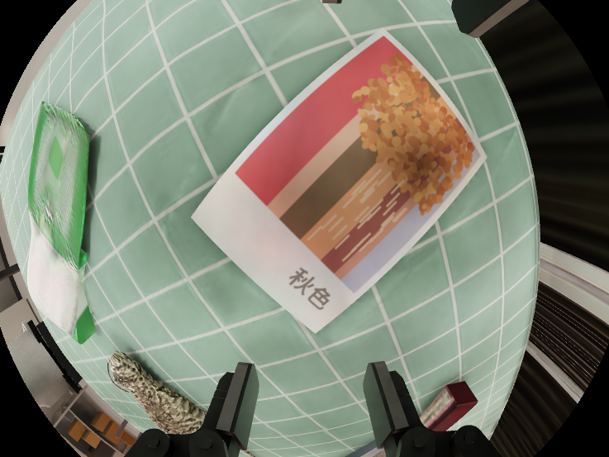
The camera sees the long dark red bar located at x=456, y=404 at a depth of 5 inches.
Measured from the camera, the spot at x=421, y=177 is 4 inches away.
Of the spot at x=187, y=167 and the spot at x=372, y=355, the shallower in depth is the spot at x=187, y=167.
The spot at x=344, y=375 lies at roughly 5 inches from the camera.
